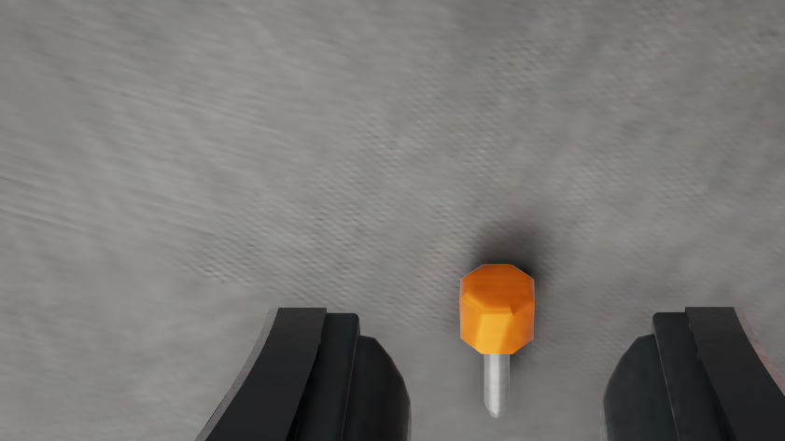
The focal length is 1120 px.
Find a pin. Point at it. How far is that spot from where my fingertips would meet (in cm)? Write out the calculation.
Where the fingertips would meet: pixel (504, 378), depth ≈ 14.3 cm
Pin: pixel (497, 304), depth ≈ 16.1 cm
Forward = object depth - fingertip depth = 16.1 - 14.3 = 1.8 cm
Right of the fingertips ≈ -0.1 cm
Down from the fingertips ≈ -0.8 cm
Distance = √(forward² + right² + down²) = √(1.8² + (-0.1)² + (-0.8)²) = 2.0 cm
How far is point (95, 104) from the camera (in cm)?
15.3
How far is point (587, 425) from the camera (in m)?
0.192
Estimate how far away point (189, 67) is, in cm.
14.9
